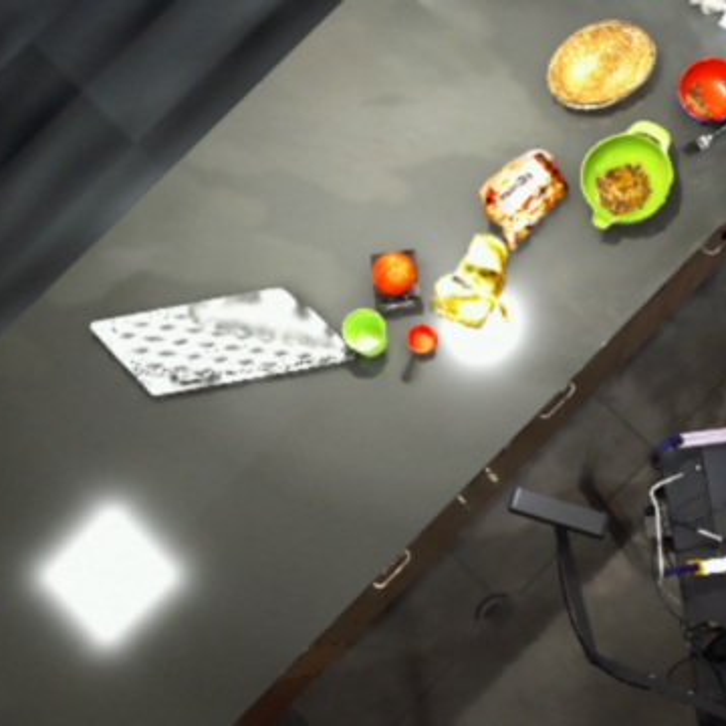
Hey, how wide's the green bowl at (618,148)?
19 cm
Camera-to-green bowl at (618,148) range?
261 cm
Give me the depth of the dark box at (390,281).
253 cm
